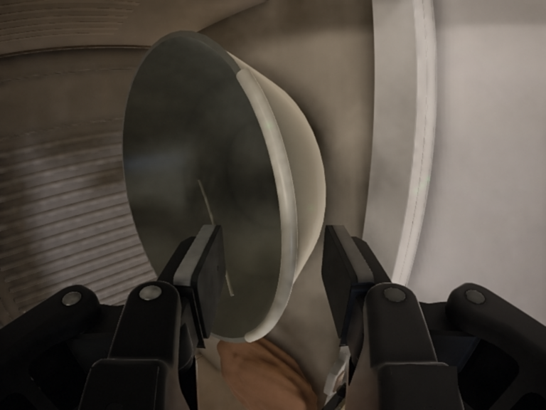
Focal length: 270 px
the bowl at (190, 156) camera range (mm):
213
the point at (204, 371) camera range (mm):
362
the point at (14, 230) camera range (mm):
174
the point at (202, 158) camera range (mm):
213
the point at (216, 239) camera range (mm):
83
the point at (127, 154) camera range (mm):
189
